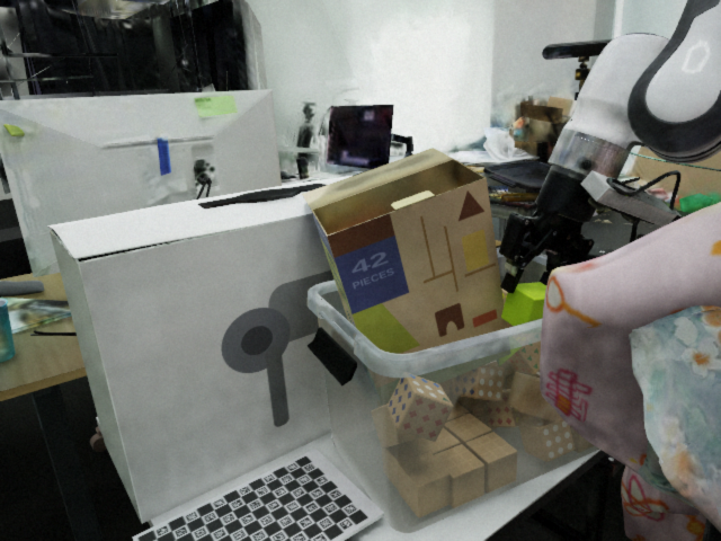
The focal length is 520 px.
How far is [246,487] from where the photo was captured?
2.579 ft

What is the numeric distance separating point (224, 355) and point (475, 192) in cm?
41.9

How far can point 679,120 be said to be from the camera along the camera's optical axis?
0.521m

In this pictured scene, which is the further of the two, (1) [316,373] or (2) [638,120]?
(1) [316,373]

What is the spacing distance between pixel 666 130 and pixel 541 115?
187.0cm

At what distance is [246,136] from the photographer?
51.56 inches

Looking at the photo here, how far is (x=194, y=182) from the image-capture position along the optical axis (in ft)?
4.097

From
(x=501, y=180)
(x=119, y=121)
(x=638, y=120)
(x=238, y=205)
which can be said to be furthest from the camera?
(x=501, y=180)

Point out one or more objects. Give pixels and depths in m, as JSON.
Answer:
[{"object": "clear storage bin", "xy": [398, 448], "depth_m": 0.647}]

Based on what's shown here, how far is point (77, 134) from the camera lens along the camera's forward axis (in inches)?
43.08

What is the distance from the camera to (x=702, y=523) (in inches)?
25.38

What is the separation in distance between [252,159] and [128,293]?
74.7 cm

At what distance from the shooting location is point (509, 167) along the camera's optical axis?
2050mm

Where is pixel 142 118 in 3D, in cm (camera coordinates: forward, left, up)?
(116.5, 48.4, 33.6)

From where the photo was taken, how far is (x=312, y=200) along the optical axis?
0.761 m

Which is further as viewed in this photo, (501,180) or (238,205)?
(501,180)

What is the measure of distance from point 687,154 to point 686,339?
272 millimetres

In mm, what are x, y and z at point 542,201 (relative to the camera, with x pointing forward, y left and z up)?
(691, -239, 91)
